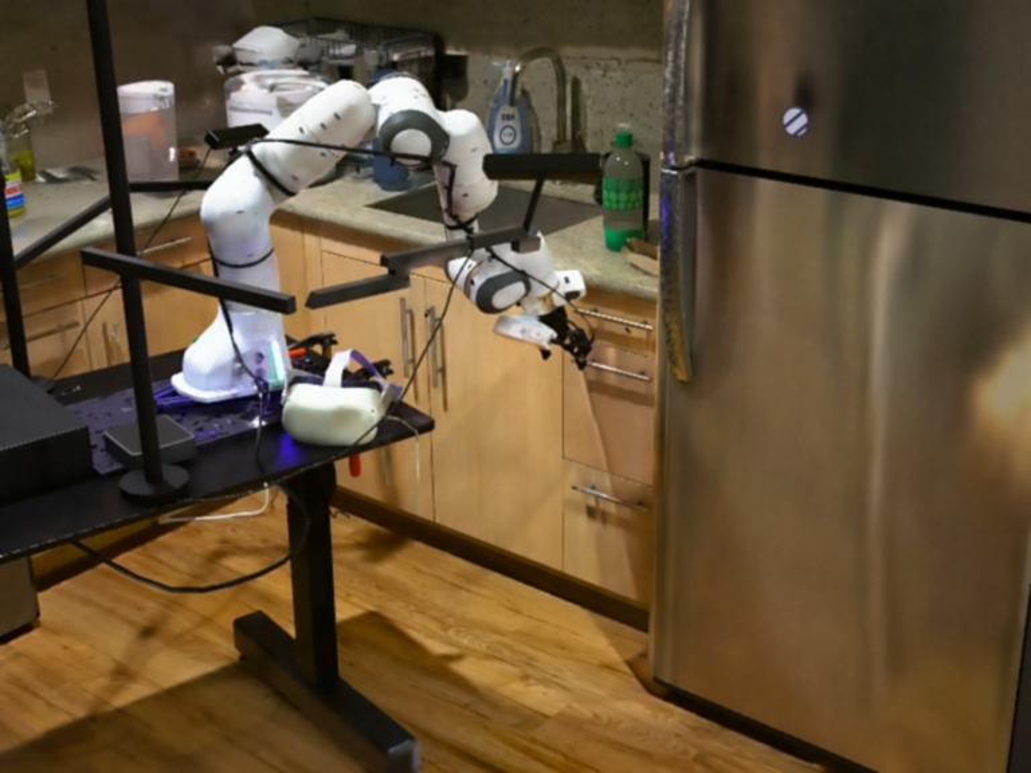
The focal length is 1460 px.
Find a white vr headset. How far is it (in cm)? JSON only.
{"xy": [314, 404], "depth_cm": 248.5}
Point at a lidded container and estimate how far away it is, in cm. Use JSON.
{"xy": [133, 99], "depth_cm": 359.6}
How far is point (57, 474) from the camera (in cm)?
238.1
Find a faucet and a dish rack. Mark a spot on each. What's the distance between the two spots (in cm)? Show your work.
Faucet: at (564, 144), depth ≈ 365.6 cm
Dish rack: at (310, 51), depth ≈ 378.2 cm
Difference in the image plane ≈ 70.3 cm
Depth difference = 378.2 − 365.6 = 12.6 cm
Distance = √(difference in the image plane² + depth difference²) = √(70.3² + 12.6²) = 71.4 cm
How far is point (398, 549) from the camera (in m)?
3.721
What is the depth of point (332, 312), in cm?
364.0
